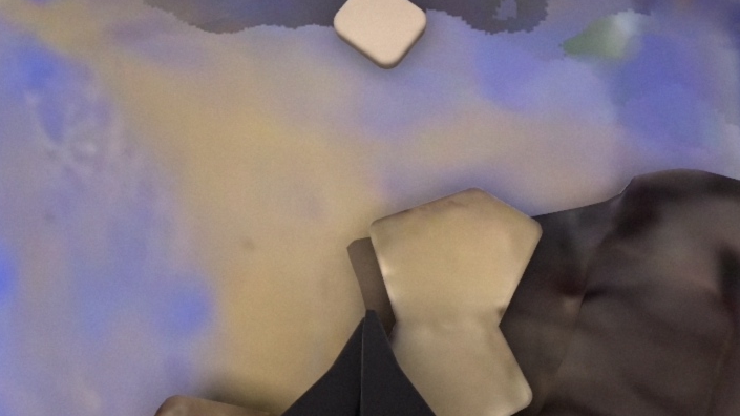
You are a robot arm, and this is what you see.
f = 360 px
### How far away does the spot at (x=14, y=165) sit from the point where this was shot?
A: 139 millimetres B: 65 millimetres
A

### how far should the hand go to the side and up or down to be in front of the spot at (x=14, y=165)
A: right 138 millimetres, up 37 millimetres B: left 138 millimetres, down 37 millimetres C: left 138 millimetres, up 37 millimetres D: right 138 millimetres, down 37 millimetres
C

### How far to the side of the end effector does the spot at (x=251, y=307) lie?
A: left 43 millimetres B: right 43 millimetres
A

### what's the forward distance to the spot at (x=251, y=307) from the fingertips along the gripper's pointing direction
A: 13 millimetres B: 24 millimetres
A

